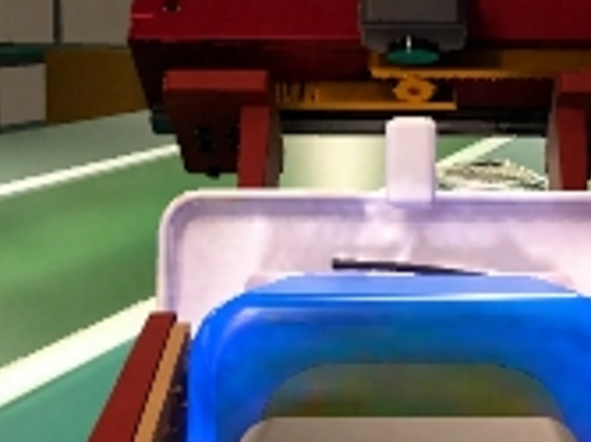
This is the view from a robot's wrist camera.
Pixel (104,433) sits 13.8 cm from the camera.
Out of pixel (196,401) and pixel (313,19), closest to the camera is pixel (196,401).
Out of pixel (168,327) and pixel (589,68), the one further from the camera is pixel (589,68).
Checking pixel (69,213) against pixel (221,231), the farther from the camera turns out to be pixel (69,213).
